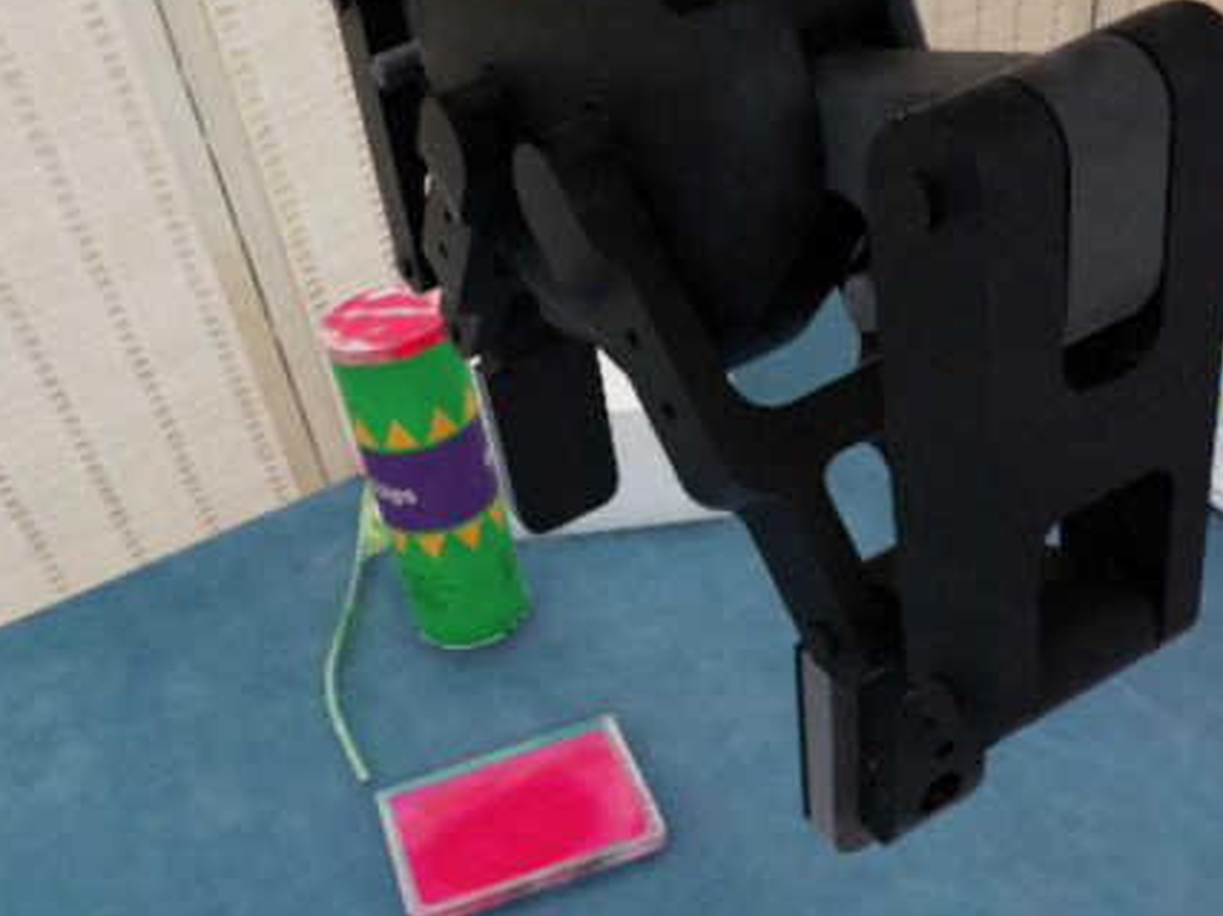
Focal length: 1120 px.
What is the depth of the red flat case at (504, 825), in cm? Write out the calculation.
True size ≈ 13.0 cm
Endpoints: (393, 863), (643, 778)
Size in pixels = √((643 - 393)² + (863 - 778)²) = 264 px
Depth = focal length × true size / size in pixels = 1120 × 13.0 / 264 = 55.2 cm
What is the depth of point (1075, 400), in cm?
8.7
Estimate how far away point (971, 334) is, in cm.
8.2
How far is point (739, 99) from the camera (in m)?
0.10
